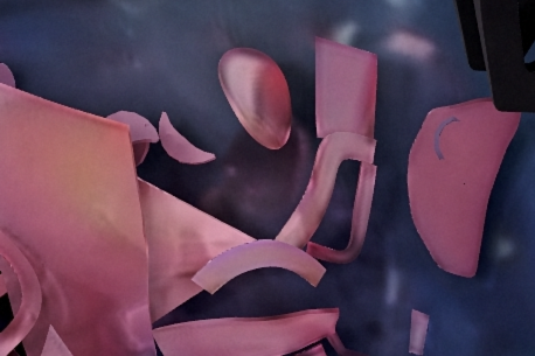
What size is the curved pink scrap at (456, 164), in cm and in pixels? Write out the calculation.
Physical size ≈ 4.9 cm
Opposite edges: (430, 254), (475, 99)
Size in the image = √((475 − 430)² + (254 − 99)²) = 161 px
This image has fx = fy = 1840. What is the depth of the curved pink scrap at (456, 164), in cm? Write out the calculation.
Distance from the camera = focal length × physical size ÷ size in the image = 1840 × 4.9 ÷ 161 = 56.0 cm
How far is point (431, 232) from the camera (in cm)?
54.6
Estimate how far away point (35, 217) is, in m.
0.536
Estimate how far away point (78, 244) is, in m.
0.533
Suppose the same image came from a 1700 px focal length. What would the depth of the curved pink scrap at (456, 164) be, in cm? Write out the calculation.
Distance from the camera = focal length × physical size ÷ size in the image = 1700 × 4.9 ÷ 161 = 51.7 cm
